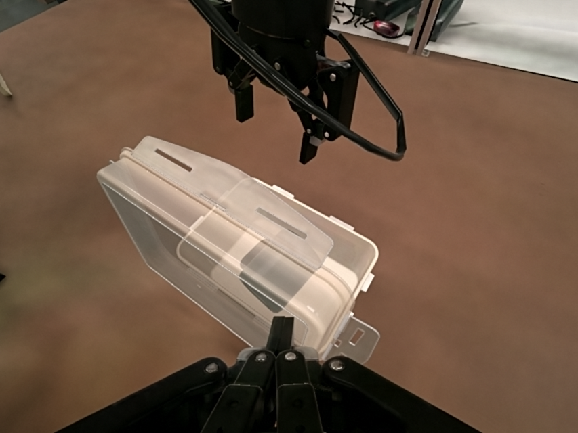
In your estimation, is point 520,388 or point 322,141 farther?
point 520,388

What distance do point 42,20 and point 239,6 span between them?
3.823 feet

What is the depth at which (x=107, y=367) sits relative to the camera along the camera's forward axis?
0.376 m

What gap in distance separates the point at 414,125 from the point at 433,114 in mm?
62

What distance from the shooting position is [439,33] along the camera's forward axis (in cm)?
73.4

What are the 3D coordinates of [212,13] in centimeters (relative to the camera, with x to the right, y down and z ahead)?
(-2.8, -7.6, 10.3)

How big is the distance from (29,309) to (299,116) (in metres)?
0.488

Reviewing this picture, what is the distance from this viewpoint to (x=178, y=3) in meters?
0.952

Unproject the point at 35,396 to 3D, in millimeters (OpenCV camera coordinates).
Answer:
(-318, 228, 366)

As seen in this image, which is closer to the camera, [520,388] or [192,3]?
[192,3]

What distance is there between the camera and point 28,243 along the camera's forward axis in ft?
1.598

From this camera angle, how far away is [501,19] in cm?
80.4

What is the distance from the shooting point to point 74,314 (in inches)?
16.40

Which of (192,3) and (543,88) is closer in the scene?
(192,3)

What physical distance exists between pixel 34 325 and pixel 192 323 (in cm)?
22.7

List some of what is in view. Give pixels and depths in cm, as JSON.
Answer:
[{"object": "plastic storage box", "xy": [303, 278], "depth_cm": 15.7}]

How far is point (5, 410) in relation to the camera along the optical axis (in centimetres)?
36.0

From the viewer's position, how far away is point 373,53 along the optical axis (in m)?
0.733
